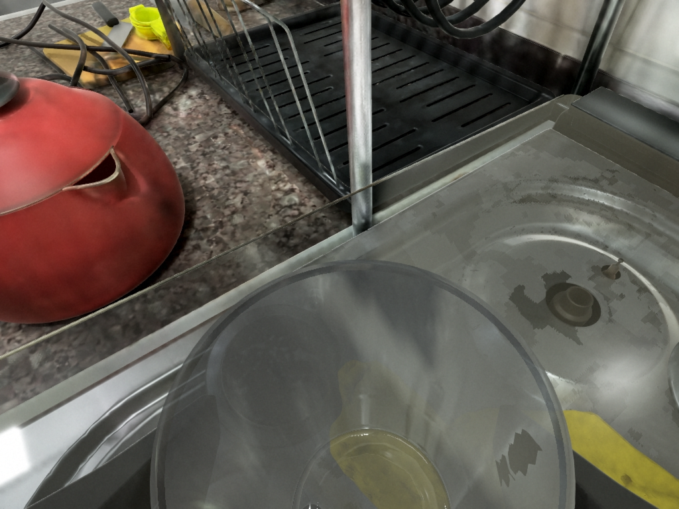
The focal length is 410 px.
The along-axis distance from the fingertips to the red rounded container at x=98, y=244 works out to 17.0 centimeters.
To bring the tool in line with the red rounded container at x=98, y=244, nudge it left.
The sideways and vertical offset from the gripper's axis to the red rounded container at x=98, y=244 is 17.3 centimeters left and 2.6 centimeters down.
